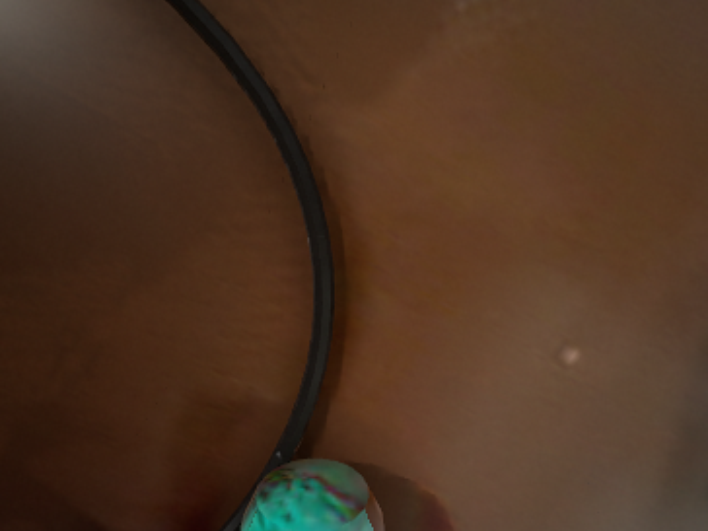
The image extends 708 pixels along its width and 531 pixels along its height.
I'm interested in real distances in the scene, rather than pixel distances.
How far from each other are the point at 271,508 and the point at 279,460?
12 millimetres

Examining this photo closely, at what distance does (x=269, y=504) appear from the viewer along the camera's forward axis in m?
0.06

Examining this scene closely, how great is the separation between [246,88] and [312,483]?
5.7 centimetres

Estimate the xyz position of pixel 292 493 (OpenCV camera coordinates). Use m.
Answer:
(-0.009, 0.032, 0.059)

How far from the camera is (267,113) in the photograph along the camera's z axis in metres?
0.06

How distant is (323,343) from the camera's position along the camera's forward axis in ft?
0.22

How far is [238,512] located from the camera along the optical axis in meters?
0.07

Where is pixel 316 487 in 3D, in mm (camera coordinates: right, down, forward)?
(-6, 32, 61)

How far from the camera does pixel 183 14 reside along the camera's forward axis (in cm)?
6.1

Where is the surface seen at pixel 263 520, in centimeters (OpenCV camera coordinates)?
(-1.3, 3.4, 5.6)

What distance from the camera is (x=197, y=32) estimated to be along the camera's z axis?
6.2cm

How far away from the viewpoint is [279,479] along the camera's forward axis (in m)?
0.06

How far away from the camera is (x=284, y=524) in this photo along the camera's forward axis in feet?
0.18

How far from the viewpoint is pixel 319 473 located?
0.06 m
